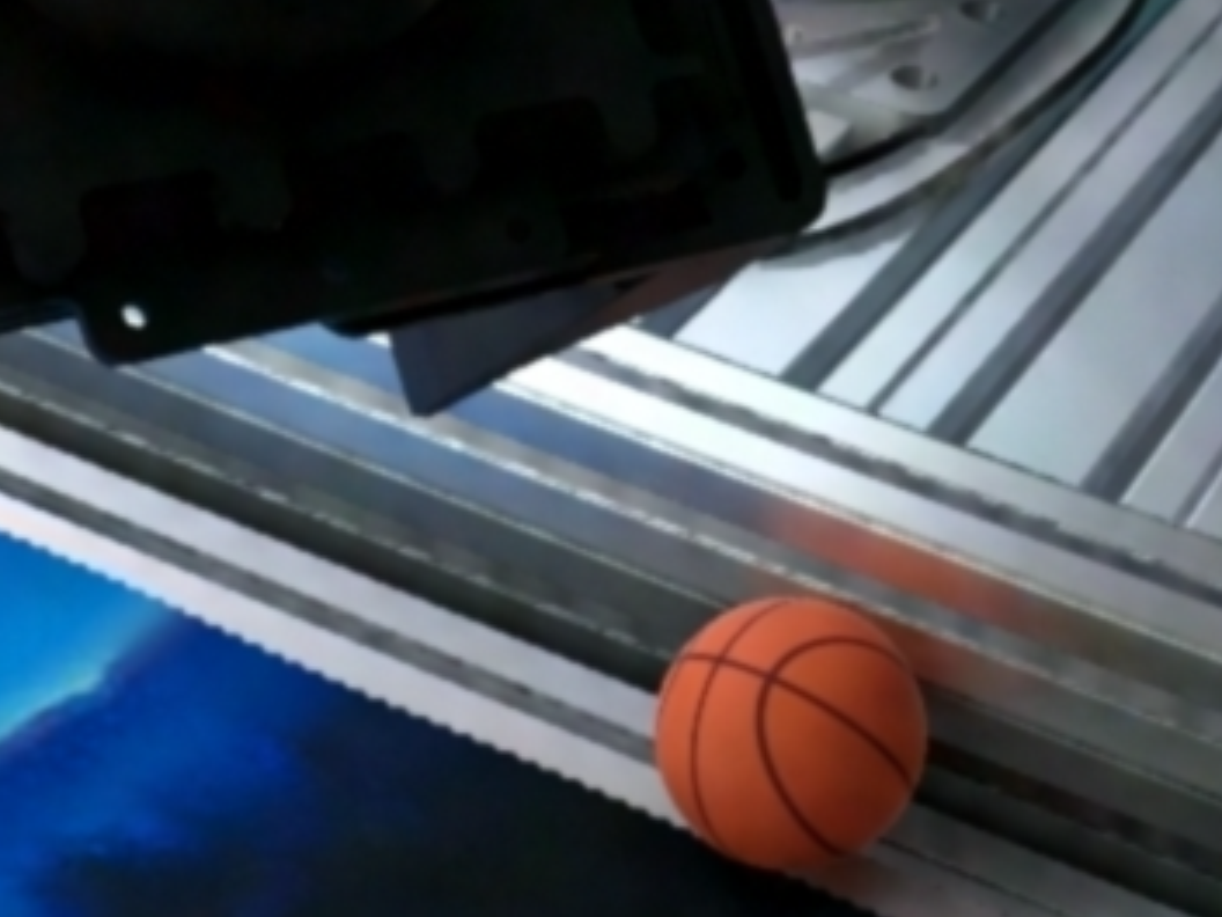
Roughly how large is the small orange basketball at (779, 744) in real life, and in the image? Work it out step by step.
True span: about 6.1 cm
Opposite edges: (694, 830), (885, 639)
Apparent span = sqrt((885 - 694)^2 + (830 - 639)^2) = 270 px
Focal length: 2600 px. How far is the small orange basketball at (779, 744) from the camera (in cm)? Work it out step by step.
Distance = focal length * true span / apparent span = 2600 * 6.1 / 270 = 58.7 cm
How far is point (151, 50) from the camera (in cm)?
24.0
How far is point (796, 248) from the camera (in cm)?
67.5
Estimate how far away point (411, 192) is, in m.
0.259
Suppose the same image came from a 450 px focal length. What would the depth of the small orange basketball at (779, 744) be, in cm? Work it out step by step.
Distance = focal length * true span / apparent span = 450 * 6.1 / 270 = 10.2 cm
